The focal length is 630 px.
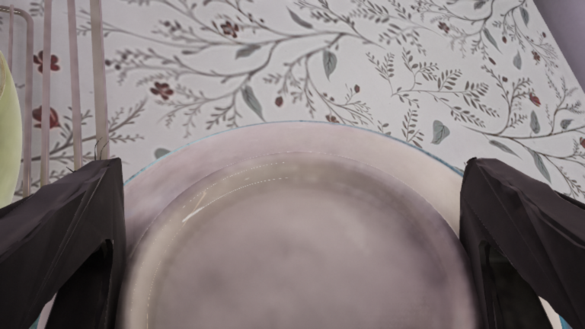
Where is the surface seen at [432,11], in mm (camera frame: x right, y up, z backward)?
(144, 158, -645)

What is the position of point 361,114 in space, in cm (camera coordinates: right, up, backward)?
(5.6, 4.1, -51.3)

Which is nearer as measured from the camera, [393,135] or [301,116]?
[301,116]

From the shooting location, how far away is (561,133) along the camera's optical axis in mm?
662

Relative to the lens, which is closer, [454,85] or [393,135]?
[393,135]

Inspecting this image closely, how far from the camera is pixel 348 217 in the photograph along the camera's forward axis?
4.37 inches

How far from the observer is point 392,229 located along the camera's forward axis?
0.11 m

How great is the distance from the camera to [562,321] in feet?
0.36

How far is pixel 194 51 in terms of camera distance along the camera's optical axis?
1.484 feet

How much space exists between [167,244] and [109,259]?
13mm

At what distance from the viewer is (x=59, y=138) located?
367mm

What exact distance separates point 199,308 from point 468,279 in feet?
0.14

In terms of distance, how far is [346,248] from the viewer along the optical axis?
0.11 meters

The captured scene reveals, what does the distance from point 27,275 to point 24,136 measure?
0.28m

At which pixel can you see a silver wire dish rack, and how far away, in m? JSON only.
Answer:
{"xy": [99, 116], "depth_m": 0.262}

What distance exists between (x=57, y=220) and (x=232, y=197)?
41mm

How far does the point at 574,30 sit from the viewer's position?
806mm

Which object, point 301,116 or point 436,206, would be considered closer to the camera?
point 436,206
